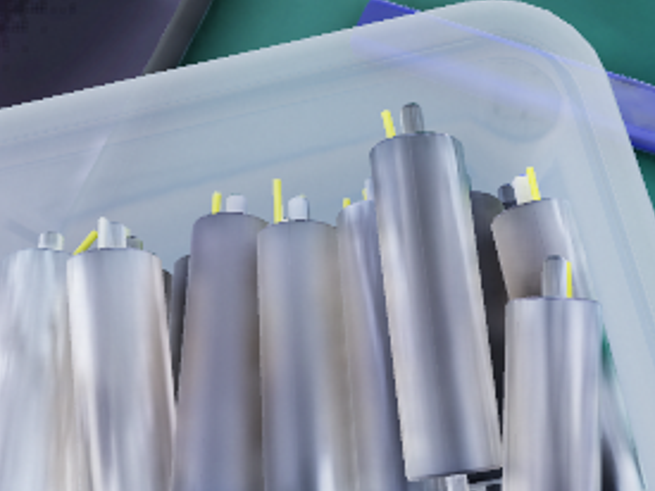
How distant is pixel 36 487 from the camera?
5.20 inches

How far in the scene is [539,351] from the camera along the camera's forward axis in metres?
0.107

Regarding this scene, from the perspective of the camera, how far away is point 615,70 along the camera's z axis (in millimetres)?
202

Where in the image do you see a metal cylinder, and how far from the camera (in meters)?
(558, 406), 0.104 meters

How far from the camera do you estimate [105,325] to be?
138mm

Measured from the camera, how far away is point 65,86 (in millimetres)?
227

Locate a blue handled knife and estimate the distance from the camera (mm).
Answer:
(639, 103), 187 mm

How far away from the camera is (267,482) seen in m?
0.126

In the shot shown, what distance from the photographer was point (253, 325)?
0.455ft

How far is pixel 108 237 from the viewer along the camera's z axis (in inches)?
5.89
